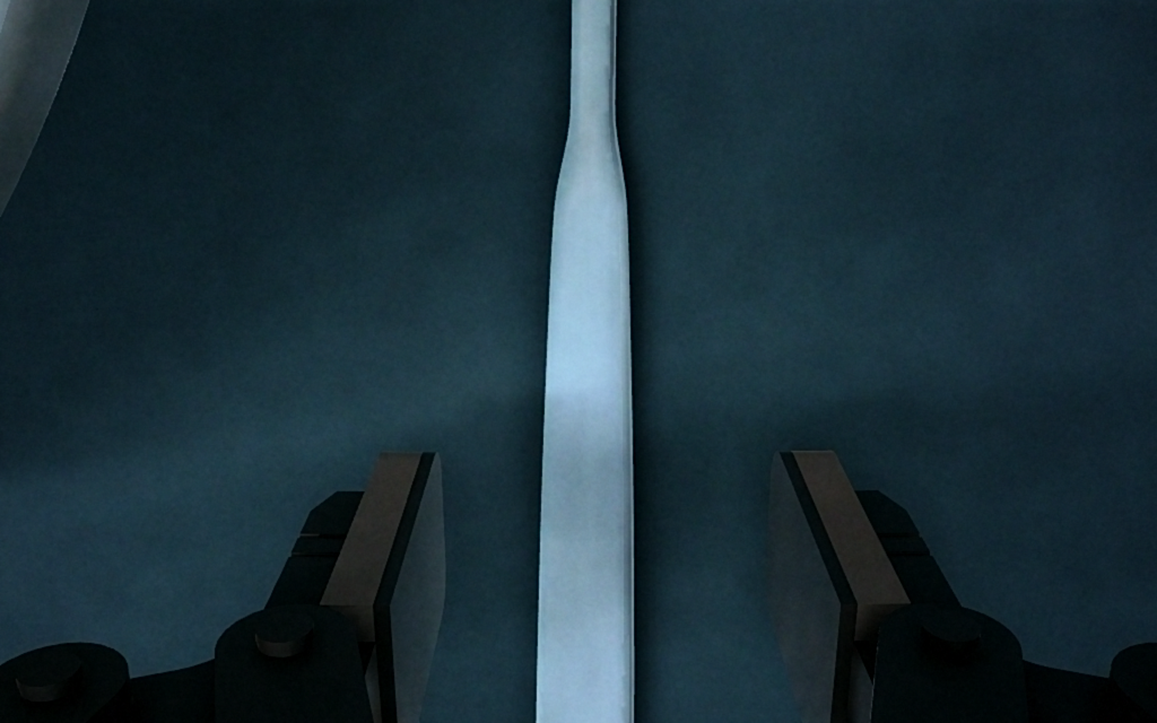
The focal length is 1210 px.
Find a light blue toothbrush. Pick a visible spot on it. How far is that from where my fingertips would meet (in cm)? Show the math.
Where the fingertips would meet: pixel (607, 540), depth: about 14.6 cm
Light blue toothbrush: pixel (585, 514), depth: about 17.0 cm
Ahead = object depth - fingertip depth = 17.0 - 14.6 = 2.4 cm
Right of the fingertips: about -0.2 cm
Down from the fingertips: about 0.0 cm
Straight-line distance = sqrt(ahead^2 + right^2 + down^2) = sqrt(2.4^2 + (-0.2)^2 + 0.0^2) = 2.4 cm
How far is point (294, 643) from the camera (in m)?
0.103
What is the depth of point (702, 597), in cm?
18.2
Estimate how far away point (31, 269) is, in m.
0.177
